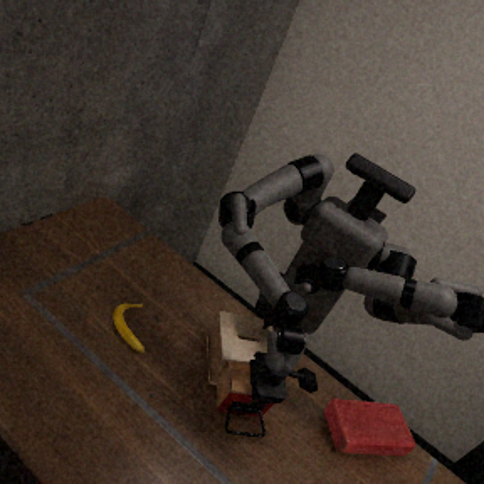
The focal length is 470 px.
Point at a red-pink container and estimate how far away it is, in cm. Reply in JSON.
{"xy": [387, 436], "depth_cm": 117.0}
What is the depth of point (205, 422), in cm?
109.7
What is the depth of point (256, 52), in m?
1.872
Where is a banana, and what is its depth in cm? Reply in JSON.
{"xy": [121, 326], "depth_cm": 119.8}
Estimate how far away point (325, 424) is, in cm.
120.1
